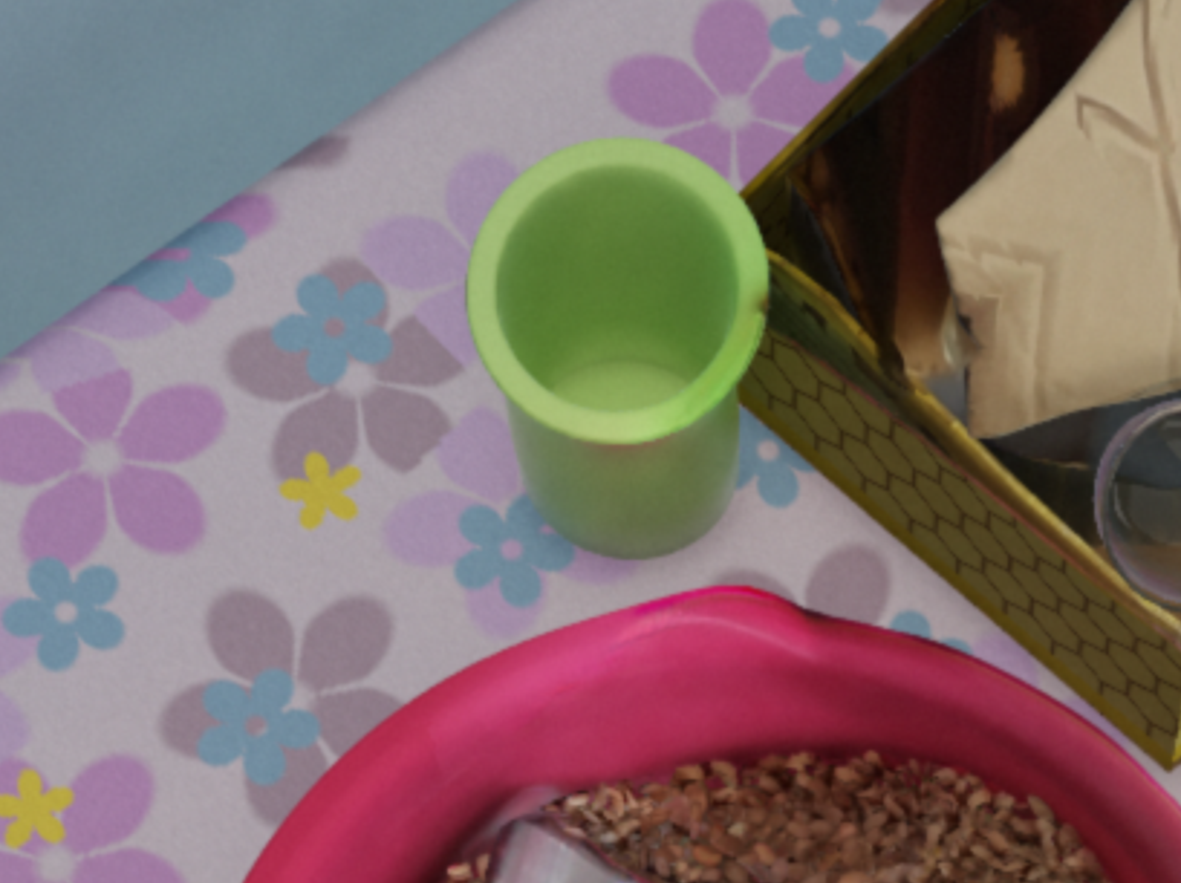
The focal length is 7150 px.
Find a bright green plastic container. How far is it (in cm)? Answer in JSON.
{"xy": [622, 243], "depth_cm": 290.5}
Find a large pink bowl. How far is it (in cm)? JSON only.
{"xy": [353, 835], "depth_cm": 271.8}
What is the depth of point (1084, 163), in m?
2.760
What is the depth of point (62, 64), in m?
3.162
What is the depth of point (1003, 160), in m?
2.760
